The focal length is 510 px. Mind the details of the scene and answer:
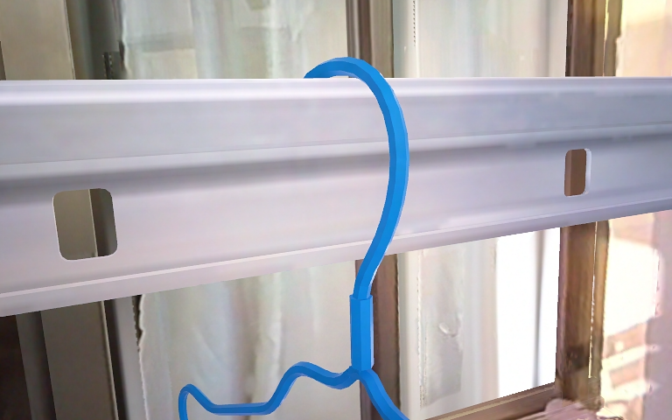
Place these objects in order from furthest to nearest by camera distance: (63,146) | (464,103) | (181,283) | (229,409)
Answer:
(229,409) → (464,103) → (181,283) → (63,146)

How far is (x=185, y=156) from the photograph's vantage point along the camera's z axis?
5.94 inches

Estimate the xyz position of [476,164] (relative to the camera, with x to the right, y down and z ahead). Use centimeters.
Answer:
(5.3, -1.7, 19.4)

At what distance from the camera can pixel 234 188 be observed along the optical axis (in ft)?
0.519

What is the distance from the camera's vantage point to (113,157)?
0.460ft

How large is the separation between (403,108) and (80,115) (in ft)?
0.314

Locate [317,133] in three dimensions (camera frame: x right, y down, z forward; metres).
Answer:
(-0.006, -0.024, 0.157)

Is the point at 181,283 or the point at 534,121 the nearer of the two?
the point at 181,283

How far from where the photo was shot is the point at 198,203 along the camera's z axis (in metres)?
0.154

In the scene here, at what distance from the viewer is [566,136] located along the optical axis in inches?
8.28

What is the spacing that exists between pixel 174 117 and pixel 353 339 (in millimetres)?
91

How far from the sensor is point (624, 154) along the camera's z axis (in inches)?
8.88

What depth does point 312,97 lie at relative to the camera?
0.508 ft

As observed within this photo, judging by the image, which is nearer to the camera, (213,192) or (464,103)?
(213,192)

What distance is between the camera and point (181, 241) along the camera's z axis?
6.06 inches

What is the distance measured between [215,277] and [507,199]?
11.7 centimetres

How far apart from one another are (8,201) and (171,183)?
4.2cm

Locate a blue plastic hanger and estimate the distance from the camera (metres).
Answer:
(359, 345), 0.172 metres
